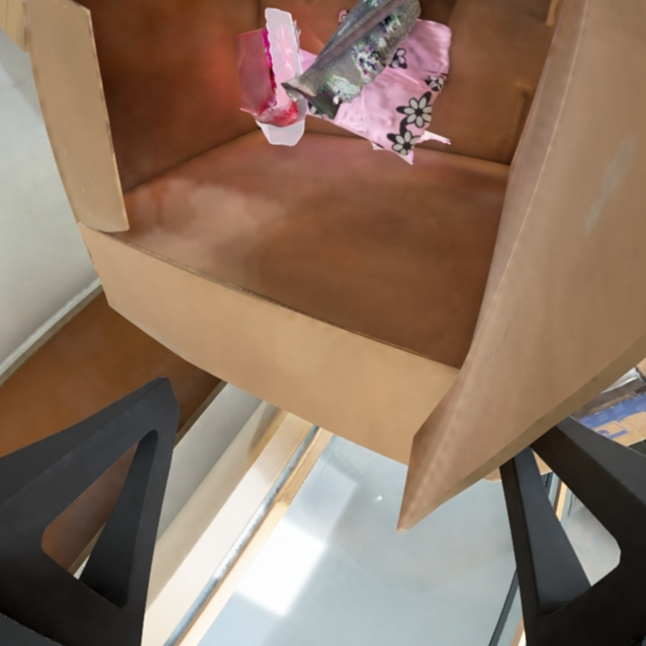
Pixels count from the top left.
(1) Tell me the distance from the camera to the bagged pink garment @ <268, 67>. (Unit: centimeters)
Solution: roughly 38.4 cm
(2) Depth ordering question: the surface at <89, 534> in front of the folded grey garment @ <378, 39> relative to the camera?
Solution: no
(3) From the camera's viewpoint, is the surface at <464, 239> closer in than the surface at <291, 9>?
Solution: yes
(4) Is the surface at <69, 550> farther from the camera than the surface at <120, 274>?
Solution: yes
